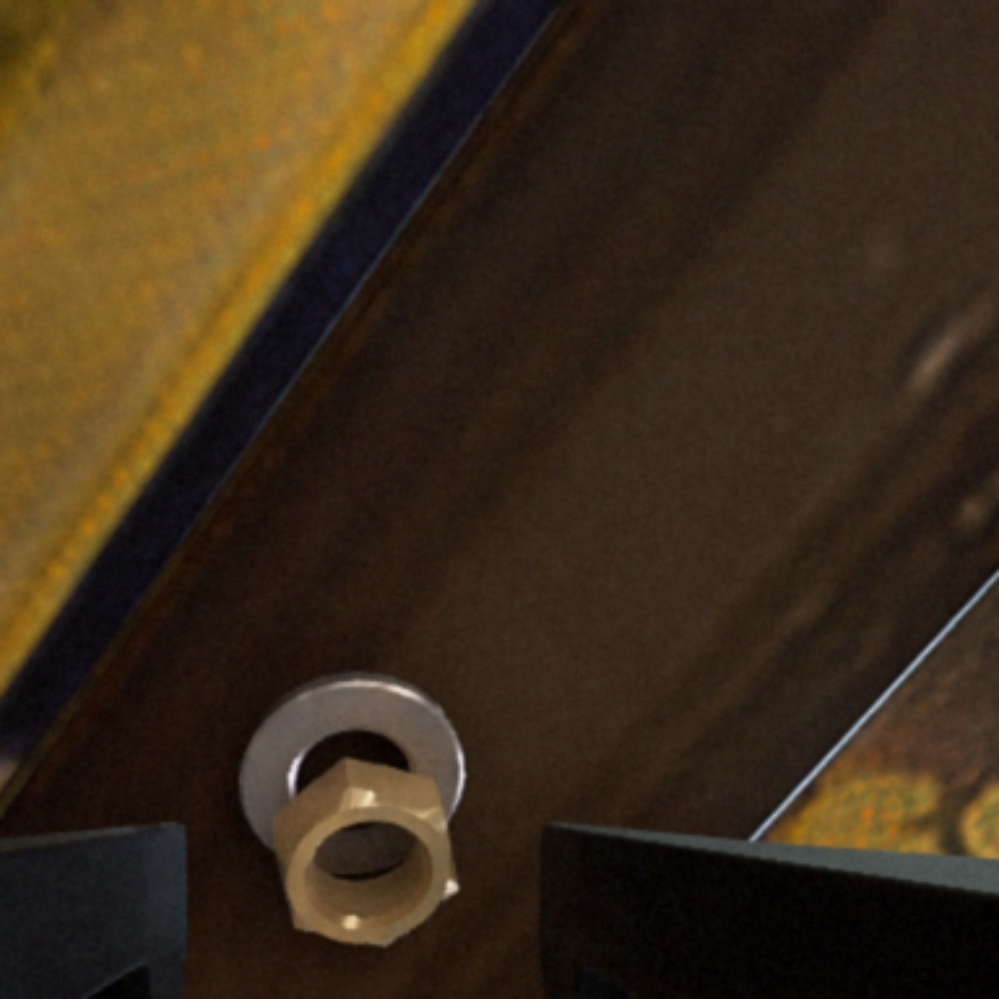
How far forward must the end effector still travel before its fingertips draw even with pixel (x=844, y=417), in cm?
=> 0.6 centimetres.
How far does the TCP still need to travel forward to reach the level of pixel (x=669, y=571), in cm?
=> 0.8 centimetres.
Side offset from my fingertips to pixel (x=844, y=417)?
1: left 4.8 centimetres 2: right 4.8 centimetres
=> 2
What is the remaining forward travel for the fingers to reach pixel (x=50, y=815), in cm?
=> 0.7 centimetres.
So if I just push forward from here, do I pass within 2 centimetres of pixel (x=669, y=571)?
1: Yes 2: No
=> 2
Sideways adjustment for pixel (x=50, y=815)?
1: left 3.2 centimetres 2: right 3.2 centimetres
=> 1
